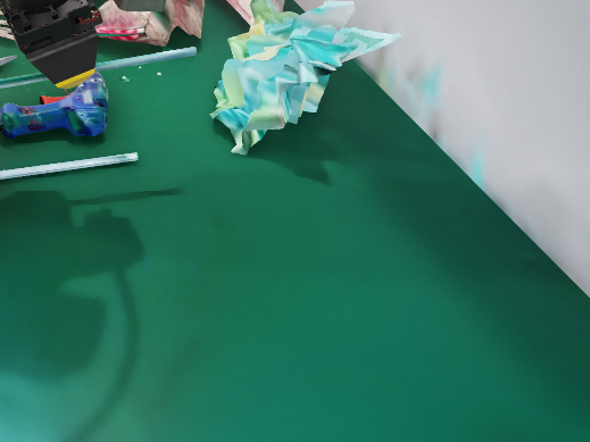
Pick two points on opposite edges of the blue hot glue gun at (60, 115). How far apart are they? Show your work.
Real size ≈ 10.9 cm
Endpoints: (4, 136), (107, 99)
Size in pixels = √((107 - 4)² + (136 - 99)²) = 109 px
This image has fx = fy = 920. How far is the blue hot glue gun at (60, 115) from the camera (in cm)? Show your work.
Distance from the camera = focal length × real size / size in pixels = 920 × 10.9 / 109 = 92.0 cm
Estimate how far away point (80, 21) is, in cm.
71.6
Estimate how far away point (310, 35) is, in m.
0.98
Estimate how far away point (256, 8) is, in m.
1.05
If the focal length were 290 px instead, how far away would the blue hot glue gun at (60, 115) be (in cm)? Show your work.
Distance from the camera = focal length × real size / size in pixels = 290 × 10.9 / 109 = 29.0 cm
